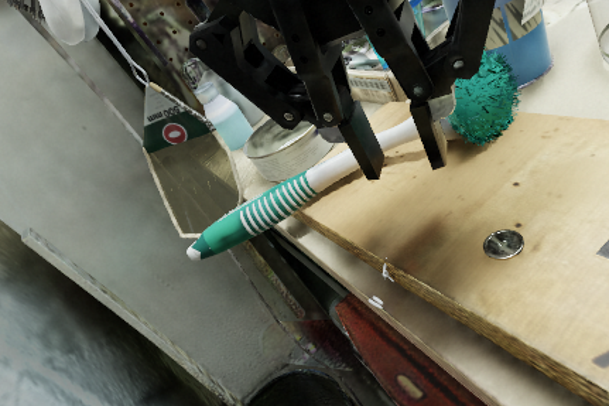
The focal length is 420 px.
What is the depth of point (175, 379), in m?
0.959
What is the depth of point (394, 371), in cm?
23.2
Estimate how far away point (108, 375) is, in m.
0.723
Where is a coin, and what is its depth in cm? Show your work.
Location: (498, 248)
Opposite edges: (483, 244), (524, 244)
Size in pixels = 524 - 483 = 41 px
Physical size ≈ 1.8 cm
Distance = focal length · physical size / size in pixels = 420 · 1.8 / 41 = 18.4 cm
